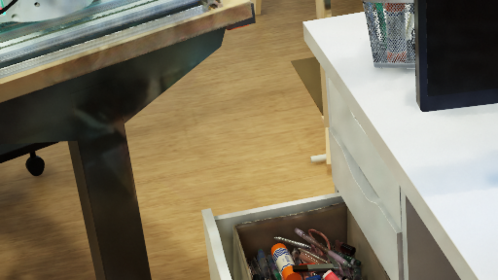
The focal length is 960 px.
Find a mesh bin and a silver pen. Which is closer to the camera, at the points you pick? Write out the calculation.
Mesh bin: at (381, 56), depth ≈ 138.5 cm
Silver pen: at (297, 244), depth ≈ 156.6 cm
Compare the depths: 138.5 < 156.6
Answer: mesh bin
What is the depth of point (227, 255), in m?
1.597
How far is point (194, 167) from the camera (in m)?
2.663
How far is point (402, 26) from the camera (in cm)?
132.6
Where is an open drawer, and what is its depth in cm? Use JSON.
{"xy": [213, 229], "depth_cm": 150.9}
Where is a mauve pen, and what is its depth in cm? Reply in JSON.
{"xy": [334, 256], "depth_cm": 151.7}
